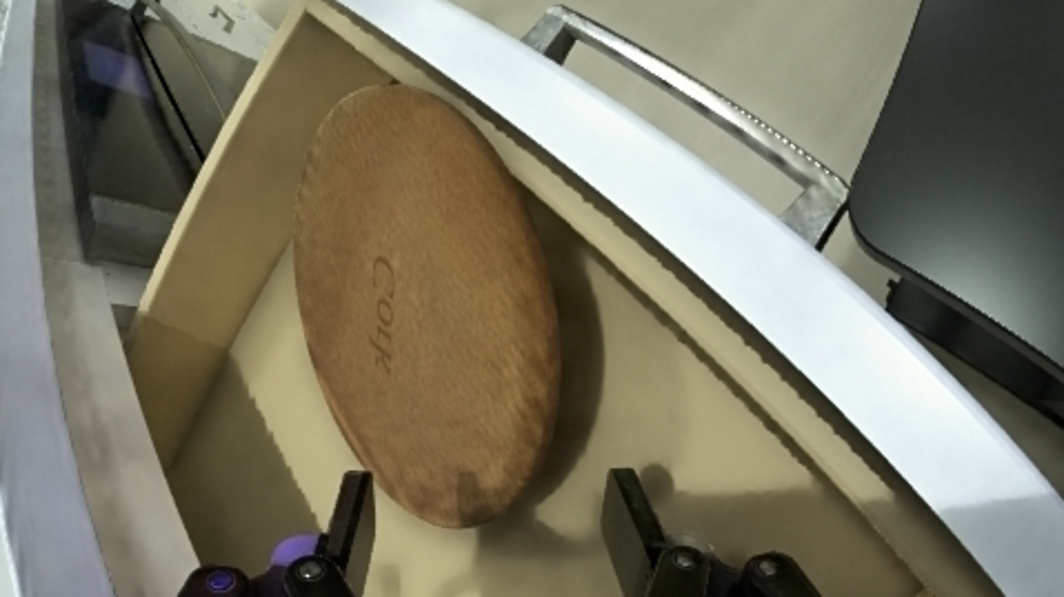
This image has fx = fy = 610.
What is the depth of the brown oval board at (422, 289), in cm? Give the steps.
Actual size ≈ 17.1 cm
Endpoints: (372, 86), (481, 523)
Apparent size = sqrt((481 - 372)^2 + (523 - 86)^2) = 450 px
Distance from the camera = focal length * actual size / apparent size = 610 * 17.1 / 450 = 23.2 cm
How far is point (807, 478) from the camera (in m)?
0.18
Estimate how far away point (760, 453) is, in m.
0.19
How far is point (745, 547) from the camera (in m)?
0.19
